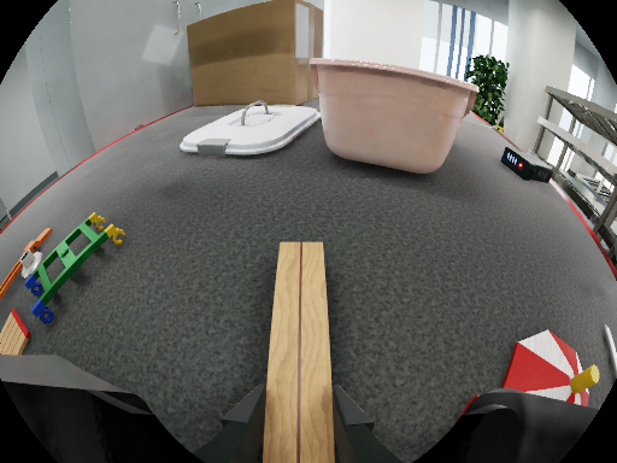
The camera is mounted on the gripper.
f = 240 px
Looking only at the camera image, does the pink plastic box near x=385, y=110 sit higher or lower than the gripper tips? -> Higher.
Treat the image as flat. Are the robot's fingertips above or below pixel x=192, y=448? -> Above.
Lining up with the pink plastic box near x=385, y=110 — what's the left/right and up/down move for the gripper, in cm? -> 9.5 cm to the right; 18.3 cm up.
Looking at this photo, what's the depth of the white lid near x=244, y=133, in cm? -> Approx. 37.1 cm.
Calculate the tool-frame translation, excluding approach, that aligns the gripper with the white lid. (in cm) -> 10.7 cm to the left; 18.2 cm up.
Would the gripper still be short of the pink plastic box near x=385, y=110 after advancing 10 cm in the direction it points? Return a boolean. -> True
